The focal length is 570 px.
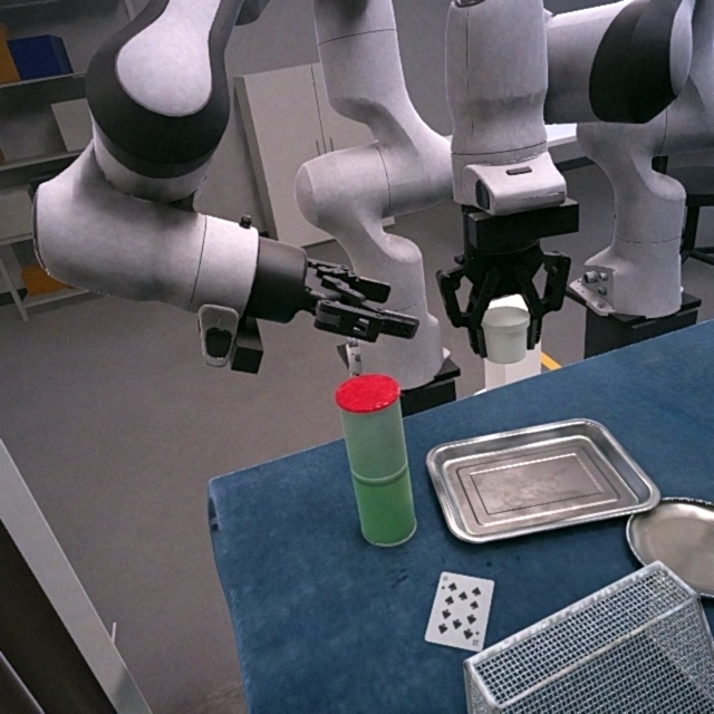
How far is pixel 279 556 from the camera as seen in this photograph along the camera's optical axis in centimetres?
69.5

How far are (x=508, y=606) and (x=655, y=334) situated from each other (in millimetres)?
697

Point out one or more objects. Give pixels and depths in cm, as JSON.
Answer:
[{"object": "small white tub", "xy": [507, 349], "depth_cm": 60.8}, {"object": "green can", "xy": [374, 442], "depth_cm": 60.8}, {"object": "white mesh rack", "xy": [509, 645], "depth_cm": 43.9}, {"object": "rectangular tray", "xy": [592, 483], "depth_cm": 72.2}, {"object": "white playing card", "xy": [456, 592], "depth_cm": 61.1}]

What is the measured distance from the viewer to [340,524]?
2.380 feet

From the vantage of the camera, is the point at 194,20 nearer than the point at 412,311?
Yes

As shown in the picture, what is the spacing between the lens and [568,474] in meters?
0.74

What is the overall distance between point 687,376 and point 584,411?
7.42 inches

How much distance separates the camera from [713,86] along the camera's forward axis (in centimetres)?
87.5

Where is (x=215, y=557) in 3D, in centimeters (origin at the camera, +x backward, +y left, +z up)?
(-71.2, 17.6, -24.9)

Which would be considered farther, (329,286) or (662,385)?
(662,385)

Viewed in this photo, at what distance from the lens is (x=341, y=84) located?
774 mm

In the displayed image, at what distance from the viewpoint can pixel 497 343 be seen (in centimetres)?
60.7

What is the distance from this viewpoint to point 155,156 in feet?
1.36

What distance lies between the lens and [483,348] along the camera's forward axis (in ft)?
2.02

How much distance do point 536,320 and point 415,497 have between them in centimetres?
28.7

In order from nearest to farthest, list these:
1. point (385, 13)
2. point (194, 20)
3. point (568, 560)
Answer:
1. point (194, 20)
2. point (568, 560)
3. point (385, 13)

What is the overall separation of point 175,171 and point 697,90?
0.83 meters

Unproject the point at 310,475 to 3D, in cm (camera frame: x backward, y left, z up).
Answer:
(-81.8, 6.6, -17.0)
